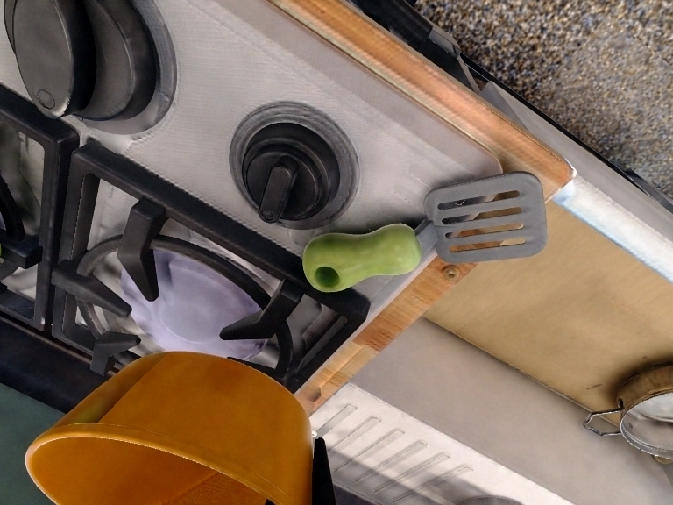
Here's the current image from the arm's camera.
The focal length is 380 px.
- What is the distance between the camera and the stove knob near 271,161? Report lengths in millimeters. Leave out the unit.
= 125
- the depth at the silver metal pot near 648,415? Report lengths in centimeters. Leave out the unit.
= 32.5
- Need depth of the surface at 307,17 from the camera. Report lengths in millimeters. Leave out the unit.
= 123
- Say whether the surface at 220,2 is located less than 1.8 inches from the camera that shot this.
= No
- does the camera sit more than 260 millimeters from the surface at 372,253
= No
